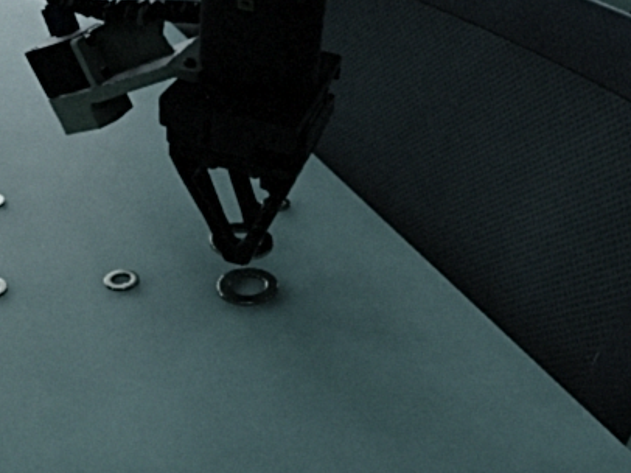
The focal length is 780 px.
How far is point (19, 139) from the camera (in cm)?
59.2
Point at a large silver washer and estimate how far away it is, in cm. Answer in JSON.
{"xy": [233, 274], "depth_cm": 46.4}
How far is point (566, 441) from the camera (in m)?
0.378
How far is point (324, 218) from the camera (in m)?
0.531
